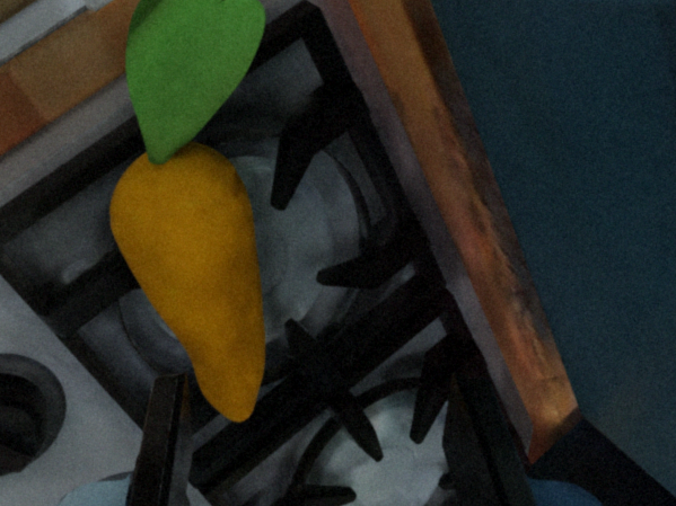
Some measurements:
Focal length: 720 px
* **camera depth of the spot at pixel (x=87, y=153):** 22.4 cm
* **range the spot at pixel (x=651, y=346) to the spot at pixel (x=586, y=109):** 9.6 cm
* **line length the orange toy vegetable located at (x=176, y=248) to the spot at pixel (x=319, y=165):** 9.1 cm
